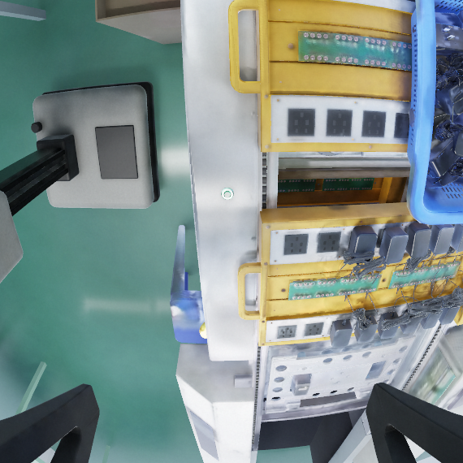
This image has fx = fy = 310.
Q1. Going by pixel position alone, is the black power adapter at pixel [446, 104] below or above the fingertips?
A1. above

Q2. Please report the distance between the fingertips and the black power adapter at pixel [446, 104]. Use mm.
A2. 412mm

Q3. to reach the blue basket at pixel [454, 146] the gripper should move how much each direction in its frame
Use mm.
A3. right 304mm / up 93mm / forward 274mm

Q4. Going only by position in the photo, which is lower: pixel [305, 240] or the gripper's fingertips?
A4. the gripper's fingertips

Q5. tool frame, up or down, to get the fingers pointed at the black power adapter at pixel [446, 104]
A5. up

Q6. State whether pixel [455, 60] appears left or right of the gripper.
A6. right

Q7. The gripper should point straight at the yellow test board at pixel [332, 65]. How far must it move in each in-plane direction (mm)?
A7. right 146mm / up 202mm

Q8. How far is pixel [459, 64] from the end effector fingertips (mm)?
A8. 446mm

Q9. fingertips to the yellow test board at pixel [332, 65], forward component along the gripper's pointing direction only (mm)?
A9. 349mm

